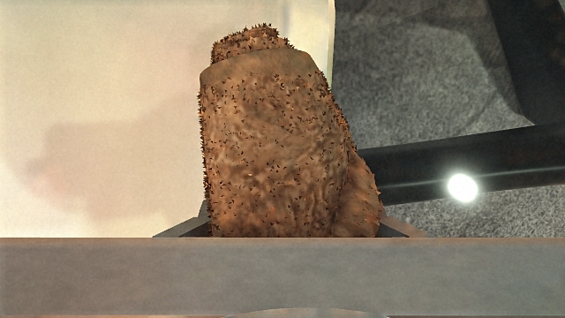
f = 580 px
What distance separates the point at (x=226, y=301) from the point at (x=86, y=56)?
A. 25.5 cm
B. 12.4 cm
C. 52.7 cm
A
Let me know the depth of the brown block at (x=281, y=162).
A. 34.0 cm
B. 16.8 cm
B
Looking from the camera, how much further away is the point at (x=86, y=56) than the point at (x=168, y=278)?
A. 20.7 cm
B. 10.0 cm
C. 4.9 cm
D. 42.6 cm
A
